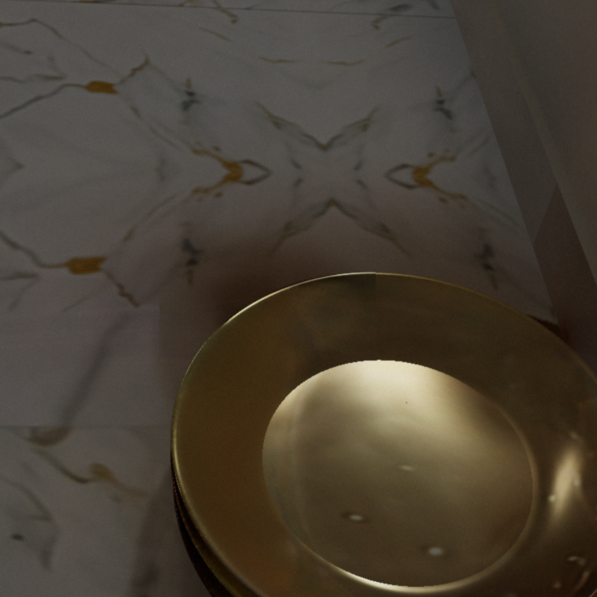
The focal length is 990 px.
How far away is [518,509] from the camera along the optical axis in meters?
0.664

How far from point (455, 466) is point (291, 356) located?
142 mm

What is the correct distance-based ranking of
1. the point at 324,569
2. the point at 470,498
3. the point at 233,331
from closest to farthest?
the point at 324,569 < the point at 470,498 < the point at 233,331

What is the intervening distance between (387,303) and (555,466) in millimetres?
173

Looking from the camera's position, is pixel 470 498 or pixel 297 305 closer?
pixel 470 498

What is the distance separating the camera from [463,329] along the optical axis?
0.754 meters

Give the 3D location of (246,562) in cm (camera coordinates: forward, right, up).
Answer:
(59.1, -3.1, -15.8)

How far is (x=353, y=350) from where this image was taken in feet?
2.451

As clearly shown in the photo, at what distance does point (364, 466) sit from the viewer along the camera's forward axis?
26.65 inches

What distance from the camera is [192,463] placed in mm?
635

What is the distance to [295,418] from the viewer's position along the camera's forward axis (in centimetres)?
70.0

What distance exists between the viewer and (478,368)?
743 mm

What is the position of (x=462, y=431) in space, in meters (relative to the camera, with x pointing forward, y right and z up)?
(0.706, 0.116, -0.094)

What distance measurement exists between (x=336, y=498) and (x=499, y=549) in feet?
0.361

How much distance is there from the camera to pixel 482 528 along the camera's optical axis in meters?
0.651

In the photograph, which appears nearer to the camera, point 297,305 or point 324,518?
point 324,518

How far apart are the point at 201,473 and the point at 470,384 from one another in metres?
0.221
